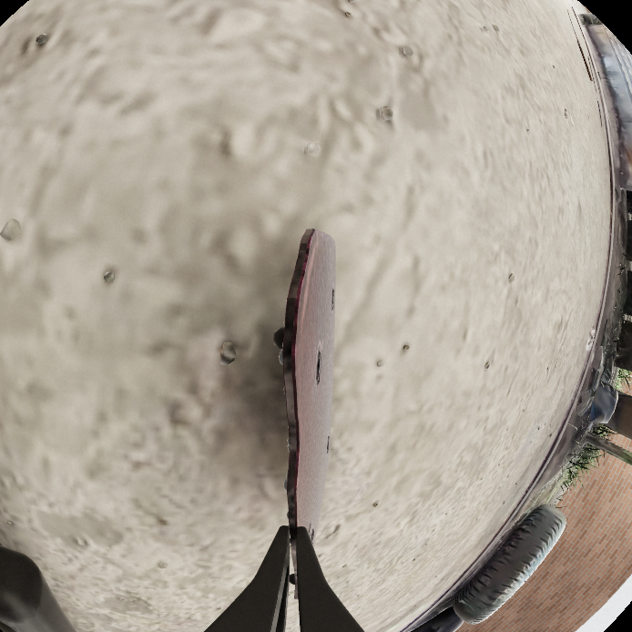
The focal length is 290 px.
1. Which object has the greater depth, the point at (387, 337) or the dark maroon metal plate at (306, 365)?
the point at (387, 337)
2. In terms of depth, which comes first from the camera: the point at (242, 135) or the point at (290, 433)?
the point at (290, 433)
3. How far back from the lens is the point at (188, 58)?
around 0.136 m
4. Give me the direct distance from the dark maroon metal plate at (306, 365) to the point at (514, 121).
around 0.484 m
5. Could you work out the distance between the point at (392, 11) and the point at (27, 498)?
around 0.596 m
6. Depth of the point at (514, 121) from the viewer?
around 0.306 m
